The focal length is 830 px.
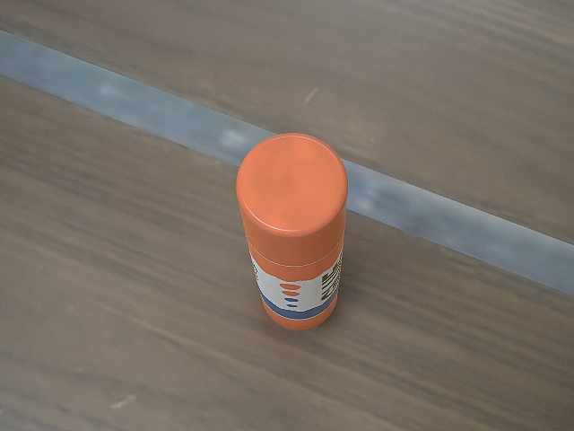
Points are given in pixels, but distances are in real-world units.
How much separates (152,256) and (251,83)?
0.079 metres

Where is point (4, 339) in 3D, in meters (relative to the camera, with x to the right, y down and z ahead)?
(-0.100, 0.044, 0.295)

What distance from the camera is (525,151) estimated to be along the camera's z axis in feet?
1.029

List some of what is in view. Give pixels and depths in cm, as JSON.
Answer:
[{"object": "orange glue stick", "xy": [281, 295], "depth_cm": 25.0}]

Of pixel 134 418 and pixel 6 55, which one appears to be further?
pixel 6 55

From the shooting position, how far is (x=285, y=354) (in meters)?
0.290

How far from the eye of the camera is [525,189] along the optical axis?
308 mm

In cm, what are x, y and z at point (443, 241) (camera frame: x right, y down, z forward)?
(5.7, 0.9, 30.3)

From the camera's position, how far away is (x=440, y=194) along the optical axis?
1.013 ft

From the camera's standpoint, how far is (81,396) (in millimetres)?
288

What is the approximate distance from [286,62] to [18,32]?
0.361 ft

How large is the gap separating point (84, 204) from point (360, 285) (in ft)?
0.351

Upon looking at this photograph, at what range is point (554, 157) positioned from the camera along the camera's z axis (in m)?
0.312

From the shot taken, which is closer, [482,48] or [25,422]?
[25,422]

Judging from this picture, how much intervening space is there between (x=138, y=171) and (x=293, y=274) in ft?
0.368

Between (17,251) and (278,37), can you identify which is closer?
(17,251)

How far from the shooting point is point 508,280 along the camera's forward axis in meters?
0.297

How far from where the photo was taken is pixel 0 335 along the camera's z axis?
29.6cm
